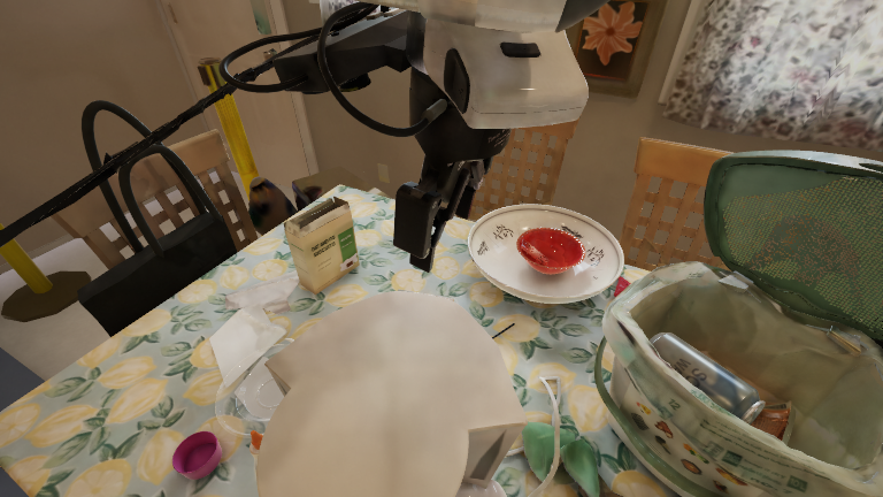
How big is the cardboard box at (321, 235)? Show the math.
Actual span ≈ 17.0 cm
Edges: (313, 207), (335, 280)
Apparent span = √((335 - 313)² + (280 - 207)²) = 76 px
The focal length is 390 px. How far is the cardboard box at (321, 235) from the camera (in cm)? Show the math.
Depth = focal length × actual span / apparent span = 390 × 17.0 / 76 = 87.2 cm
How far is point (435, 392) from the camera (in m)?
0.306
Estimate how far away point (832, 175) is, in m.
0.391
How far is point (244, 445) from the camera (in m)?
0.584
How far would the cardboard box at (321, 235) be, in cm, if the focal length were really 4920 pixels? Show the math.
Depth = focal length × actual span / apparent span = 4920 × 17.0 / 76 = 1100.5 cm
